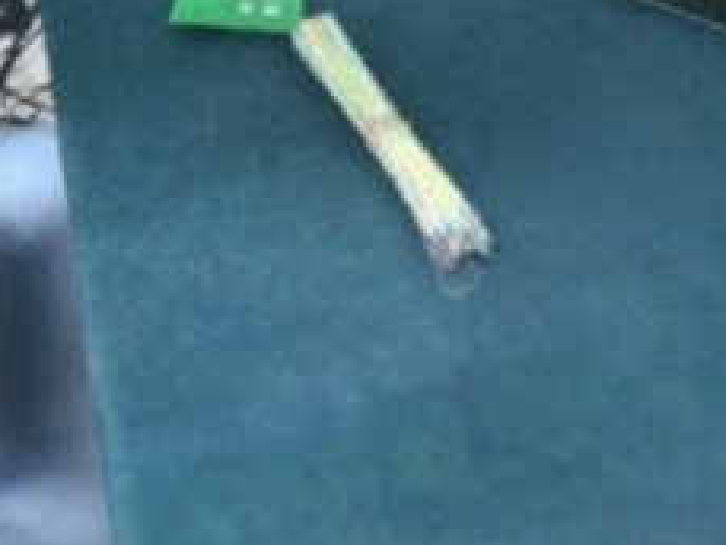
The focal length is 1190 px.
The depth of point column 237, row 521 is 565 millimetres.
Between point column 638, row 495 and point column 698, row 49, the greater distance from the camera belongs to point column 698, row 49.
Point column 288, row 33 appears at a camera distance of 799 millimetres.
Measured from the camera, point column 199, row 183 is 708 millimetres away.
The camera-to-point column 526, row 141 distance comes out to 736 millimetres.
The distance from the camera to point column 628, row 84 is 773 millimetres.
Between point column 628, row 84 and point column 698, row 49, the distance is 64 millimetres.
